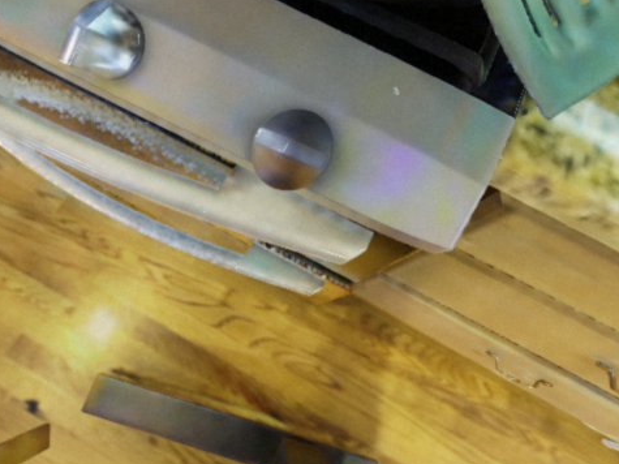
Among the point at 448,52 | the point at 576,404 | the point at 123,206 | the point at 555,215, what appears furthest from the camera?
the point at 576,404

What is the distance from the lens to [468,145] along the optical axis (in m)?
0.23

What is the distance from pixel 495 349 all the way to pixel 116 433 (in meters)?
0.87

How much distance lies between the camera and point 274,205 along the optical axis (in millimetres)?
297

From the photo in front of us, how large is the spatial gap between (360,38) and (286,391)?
95.2 centimetres

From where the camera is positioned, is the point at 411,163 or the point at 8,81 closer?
the point at 411,163

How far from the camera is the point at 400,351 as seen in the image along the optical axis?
3.646 feet

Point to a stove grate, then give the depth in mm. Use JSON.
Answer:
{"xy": [411, 33], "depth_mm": 230}

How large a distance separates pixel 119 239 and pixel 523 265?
1014mm

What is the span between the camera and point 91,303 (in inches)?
41.46

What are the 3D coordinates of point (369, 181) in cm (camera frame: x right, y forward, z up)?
(3.6, 23.6, 3.2)

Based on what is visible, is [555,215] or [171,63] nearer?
[171,63]

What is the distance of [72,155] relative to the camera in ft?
0.94

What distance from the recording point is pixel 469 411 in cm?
109.8

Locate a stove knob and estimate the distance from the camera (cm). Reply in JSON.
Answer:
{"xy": [100, 29], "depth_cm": 21.4}

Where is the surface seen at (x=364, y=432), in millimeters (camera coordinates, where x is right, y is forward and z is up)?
(135, 1060, -484)

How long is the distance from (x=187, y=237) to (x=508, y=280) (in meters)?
0.42

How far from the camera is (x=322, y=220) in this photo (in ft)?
0.98

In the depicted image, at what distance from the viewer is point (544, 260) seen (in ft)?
1.17
